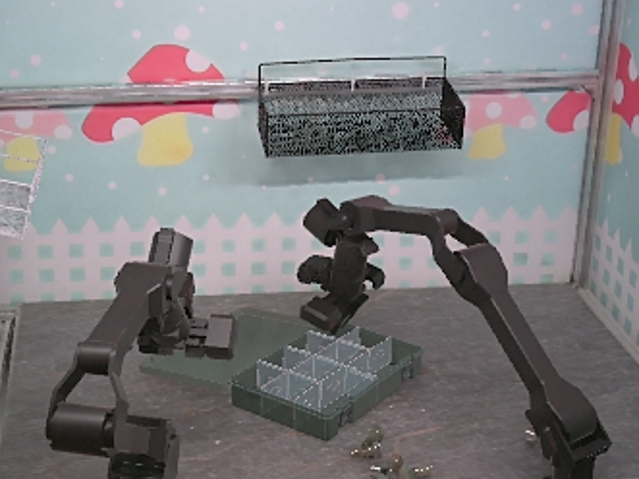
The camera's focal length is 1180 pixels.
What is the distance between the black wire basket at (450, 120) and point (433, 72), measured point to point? Approximately 0.18 m
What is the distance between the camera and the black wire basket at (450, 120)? Approximately 2.13 m
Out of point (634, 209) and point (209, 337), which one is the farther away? Point (634, 209)
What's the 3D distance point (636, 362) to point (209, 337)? Approximately 0.86 m
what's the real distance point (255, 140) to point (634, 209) Approximately 0.72 m
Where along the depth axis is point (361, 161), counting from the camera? Approximately 2.33 m
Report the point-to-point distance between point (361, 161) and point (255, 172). Approximately 0.21 m
